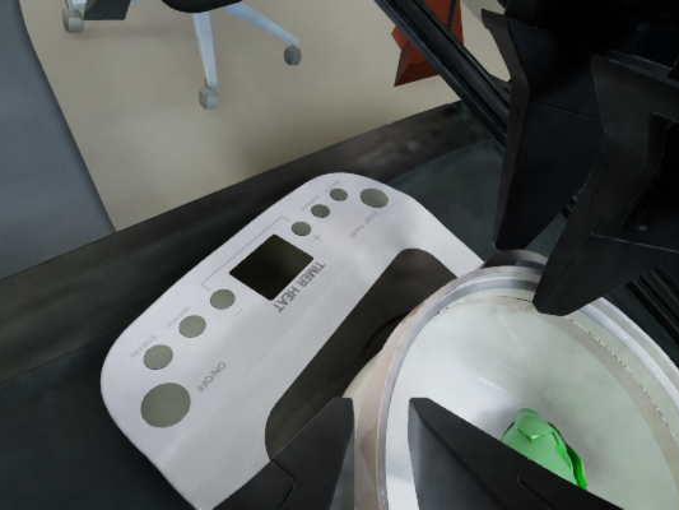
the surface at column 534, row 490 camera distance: 6.1 cm
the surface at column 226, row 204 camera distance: 22.6 cm
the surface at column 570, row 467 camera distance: 15.4 cm
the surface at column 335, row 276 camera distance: 18.7 cm
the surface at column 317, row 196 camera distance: 21.7 cm
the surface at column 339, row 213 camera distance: 21.1 cm
